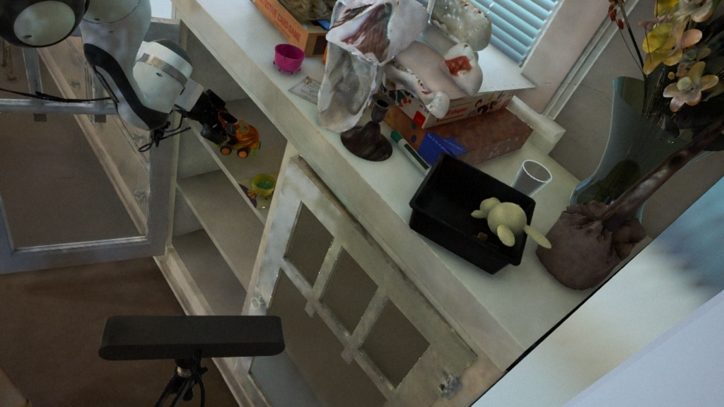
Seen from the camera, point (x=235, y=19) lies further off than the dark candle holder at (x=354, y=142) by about 8 inches.
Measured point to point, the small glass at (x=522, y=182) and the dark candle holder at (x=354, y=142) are 12 inches apart.
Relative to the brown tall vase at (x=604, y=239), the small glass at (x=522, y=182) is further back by 6 inches.
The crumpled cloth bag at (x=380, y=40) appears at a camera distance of 30 inches.
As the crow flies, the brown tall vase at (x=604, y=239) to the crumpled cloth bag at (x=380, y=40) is 18 inches.
